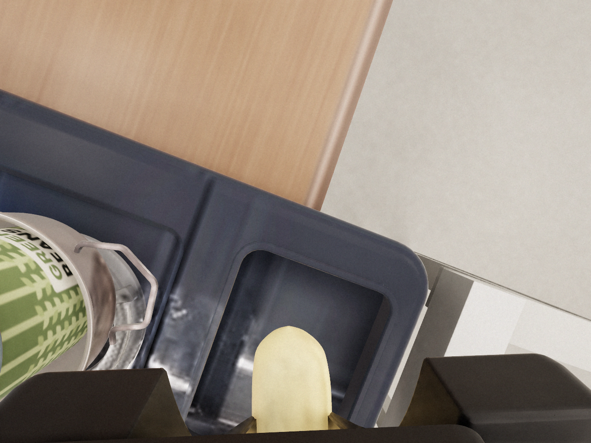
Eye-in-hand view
From this vantage point, how far off is the grey pot located at <70, 250>?
12.7 cm
How far does the camera sit from the yellow corn cob located at <301, 398>?
12.2 cm
Looking at this photo, what's the depth of the point at <336, 220>?
16.6 cm
How far from the camera would you say the point at <328, 326> is?
19.5 cm
Tell me how far into the scene the point at <14, 293> sits, measured from the camera.
10.6 cm
